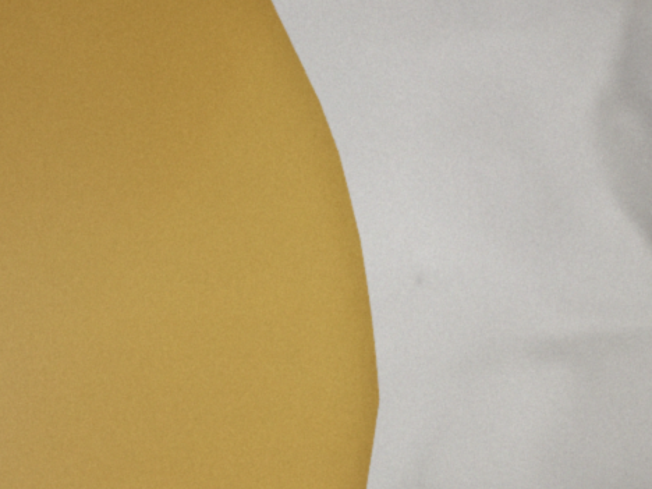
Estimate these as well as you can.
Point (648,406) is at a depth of 9.1 centimetres.
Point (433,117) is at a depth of 9.9 centimetres.
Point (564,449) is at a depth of 9.1 centimetres.
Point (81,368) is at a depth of 9.7 centimetres.
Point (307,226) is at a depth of 10.0 centimetres.
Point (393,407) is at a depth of 9.3 centimetres.
